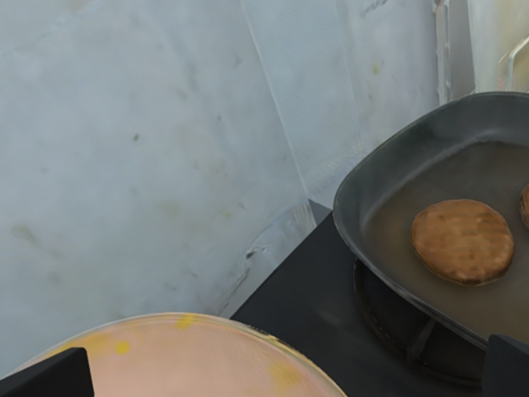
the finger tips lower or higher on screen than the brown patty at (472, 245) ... lower
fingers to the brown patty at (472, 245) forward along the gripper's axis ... 0.229 metres
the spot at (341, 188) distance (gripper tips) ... 0.299 metres
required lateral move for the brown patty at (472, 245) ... right
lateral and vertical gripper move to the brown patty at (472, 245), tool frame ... 0.142 metres to the right, then 0.082 metres down
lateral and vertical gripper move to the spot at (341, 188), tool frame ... 0.043 metres to the right, then 0.054 metres down
